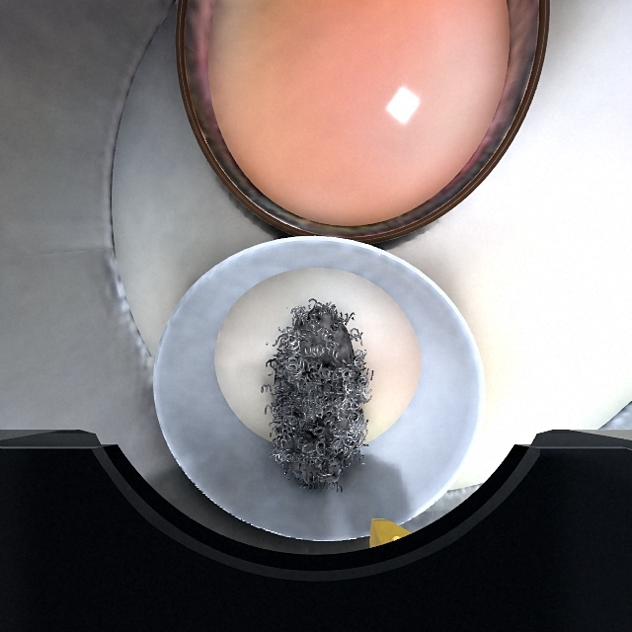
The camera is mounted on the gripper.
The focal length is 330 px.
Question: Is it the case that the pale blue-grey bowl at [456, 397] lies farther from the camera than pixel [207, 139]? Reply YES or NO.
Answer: YES

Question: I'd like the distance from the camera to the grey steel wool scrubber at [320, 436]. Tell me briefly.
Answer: It's about 15.8 cm away.

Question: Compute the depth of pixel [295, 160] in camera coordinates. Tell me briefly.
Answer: That's 13.5 cm.

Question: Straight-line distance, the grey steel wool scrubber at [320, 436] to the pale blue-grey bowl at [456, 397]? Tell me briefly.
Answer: It comes to 6.5 cm.

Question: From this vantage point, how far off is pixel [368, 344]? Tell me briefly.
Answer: 16.5 cm from the camera.

